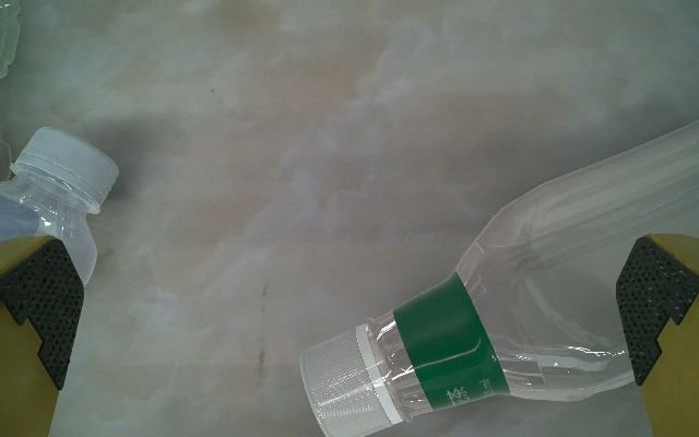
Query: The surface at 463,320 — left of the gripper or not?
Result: no
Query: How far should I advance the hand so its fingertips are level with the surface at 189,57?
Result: 0.185 m
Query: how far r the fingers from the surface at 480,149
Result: 0.149 m
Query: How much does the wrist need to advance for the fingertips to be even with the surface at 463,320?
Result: 0.036 m
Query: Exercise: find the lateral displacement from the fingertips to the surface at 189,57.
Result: left 0.073 m
